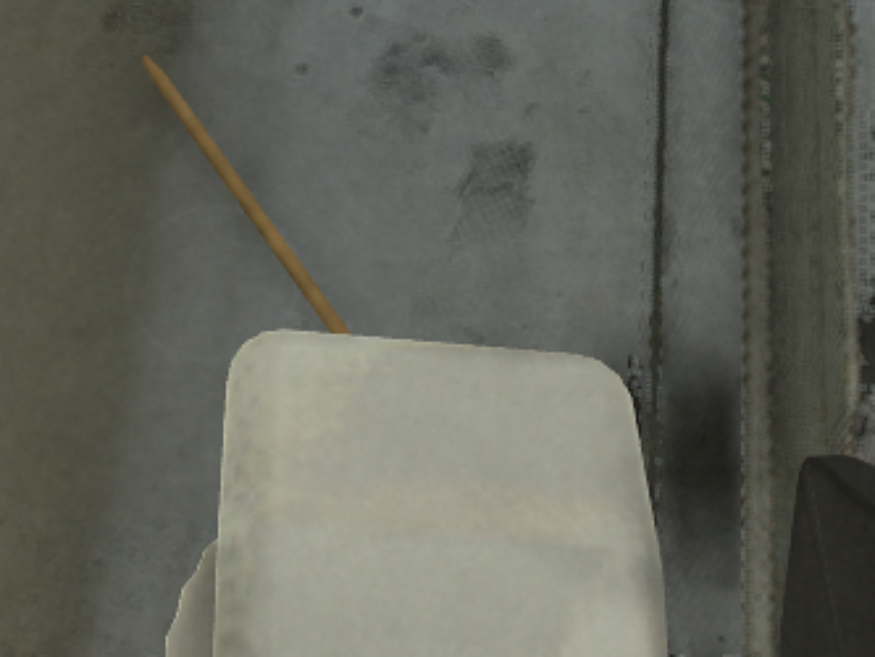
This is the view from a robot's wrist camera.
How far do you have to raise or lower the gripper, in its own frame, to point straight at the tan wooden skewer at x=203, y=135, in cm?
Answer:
Down 8.5 centimeters.
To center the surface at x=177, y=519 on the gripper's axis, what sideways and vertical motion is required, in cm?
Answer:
Left 3.2 centimeters, then down 13.4 centimeters.
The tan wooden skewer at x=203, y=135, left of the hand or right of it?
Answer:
Left.
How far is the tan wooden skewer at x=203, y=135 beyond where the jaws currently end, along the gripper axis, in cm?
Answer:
~25.5 centimeters.
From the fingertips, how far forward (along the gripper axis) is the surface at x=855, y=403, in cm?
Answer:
~17.8 centimeters.
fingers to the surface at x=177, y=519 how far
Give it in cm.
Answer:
~23.4 centimeters.
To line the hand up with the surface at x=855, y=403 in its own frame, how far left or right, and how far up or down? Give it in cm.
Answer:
Right 8.7 centimeters, then down 10.2 centimeters.
